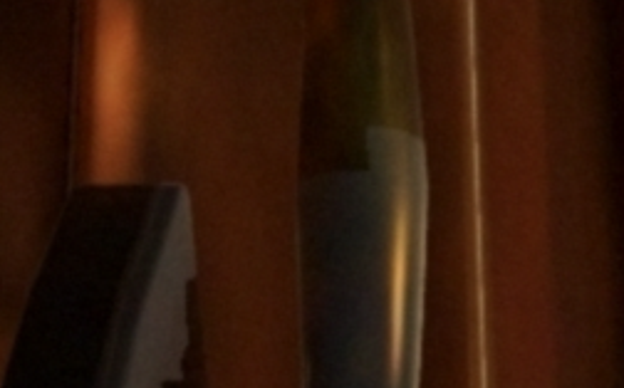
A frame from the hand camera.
Checking: how far is point (x=305, y=43) from my camera right now? Tell me briefly. Answer: Estimated at 11.7 cm.
the depth at point (x=365, y=67)? Answer in a sentence. Answer: I'd say 11.3 cm.
quick q: point (x=375, y=102) under 20 cm from the cam? Answer: yes
